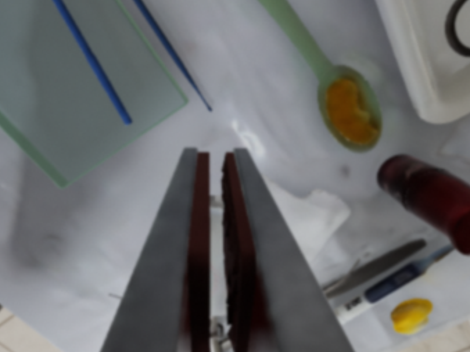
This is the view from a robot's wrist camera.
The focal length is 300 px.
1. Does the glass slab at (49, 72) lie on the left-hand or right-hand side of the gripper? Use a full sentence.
Horizontally, the glass slab at (49, 72) is offset from the gripper to the left.
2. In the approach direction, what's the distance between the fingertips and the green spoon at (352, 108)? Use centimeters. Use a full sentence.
To be level with the green spoon at (352, 108), the gripper must still advance 6.9 centimeters.
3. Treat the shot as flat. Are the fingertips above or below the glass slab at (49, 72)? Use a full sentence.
In the shot, the fingertips are below the glass slab at (49, 72).
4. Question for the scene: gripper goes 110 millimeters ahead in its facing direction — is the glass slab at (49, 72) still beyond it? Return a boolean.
false
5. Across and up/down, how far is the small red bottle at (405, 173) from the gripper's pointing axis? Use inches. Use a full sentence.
Aligning the claw with the small red bottle at (405, 173) in the gripper frame takes 3.4 inches right and 0.7 inches down.
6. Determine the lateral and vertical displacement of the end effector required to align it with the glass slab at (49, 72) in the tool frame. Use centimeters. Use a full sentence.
The in-plane displacement from the gripper axis to the glass slab at (49, 72) amounts to 7.1 centimeters left and 2.3 centimeters up.
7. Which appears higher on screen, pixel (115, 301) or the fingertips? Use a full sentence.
The fingertips are higher in the picture.
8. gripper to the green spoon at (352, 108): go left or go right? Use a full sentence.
For alignment with the green spoon at (352, 108), the direction of travel is right.
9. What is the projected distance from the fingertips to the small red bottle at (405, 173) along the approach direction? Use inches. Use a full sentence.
The approach depth from the fingertips to the small red bottle at (405, 173) is about 2.0 inches.
